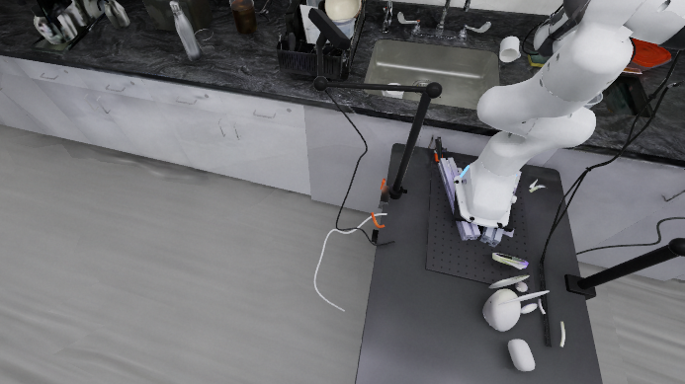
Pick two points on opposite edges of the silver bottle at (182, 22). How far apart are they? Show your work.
True size ≈ 26.0 cm
Opposite edges: (174, 0), (195, 60)
Apparent size = sqrt((195 - 174)^2 + (60 - 0)^2) = 64 px
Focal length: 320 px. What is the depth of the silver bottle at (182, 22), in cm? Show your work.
Depth = focal length * true size / apparent size = 320 * 26.0 / 64 = 130.0 cm
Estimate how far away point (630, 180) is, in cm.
117.9
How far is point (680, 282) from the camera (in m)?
1.620
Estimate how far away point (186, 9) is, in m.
1.497
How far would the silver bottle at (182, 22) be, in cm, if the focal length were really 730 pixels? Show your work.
Depth = focal length * true size / apparent size = 730 * 26.0 / 64 = 296.6 cm
